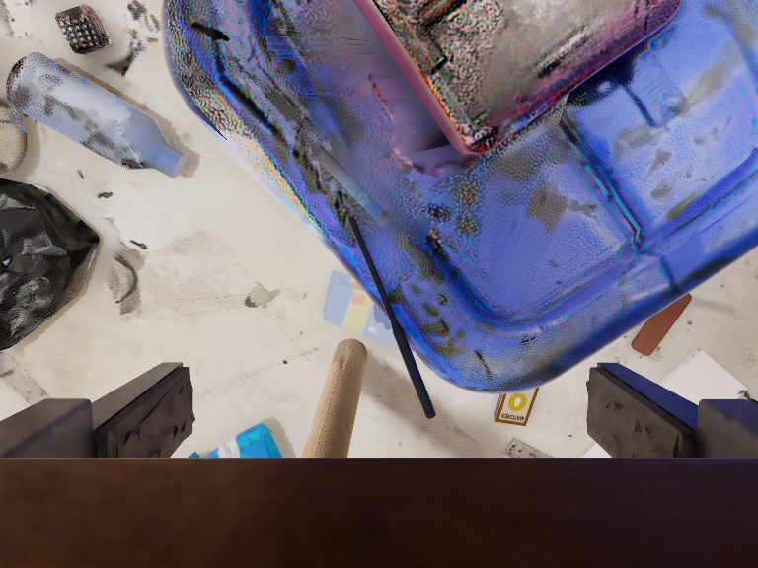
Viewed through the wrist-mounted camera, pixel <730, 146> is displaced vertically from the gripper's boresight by 6.7 centimetres up.
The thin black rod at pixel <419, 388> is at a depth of 26.8 centimetres.
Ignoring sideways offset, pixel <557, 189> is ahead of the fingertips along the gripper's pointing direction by 12.7 centimetres.
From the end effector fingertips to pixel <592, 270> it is 16.5 centimetres.
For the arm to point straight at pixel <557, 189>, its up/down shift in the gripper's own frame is 5.0 centimetres up.
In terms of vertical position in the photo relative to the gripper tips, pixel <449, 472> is further down.
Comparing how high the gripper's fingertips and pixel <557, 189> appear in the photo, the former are lower.
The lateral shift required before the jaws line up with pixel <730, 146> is 14.1 centimetres to the right.
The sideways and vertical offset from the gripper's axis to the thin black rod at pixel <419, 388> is 1.7 centimetres to the right and 4.0 centimetres down.
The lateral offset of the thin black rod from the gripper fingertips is 1.7 centimetres to the right.
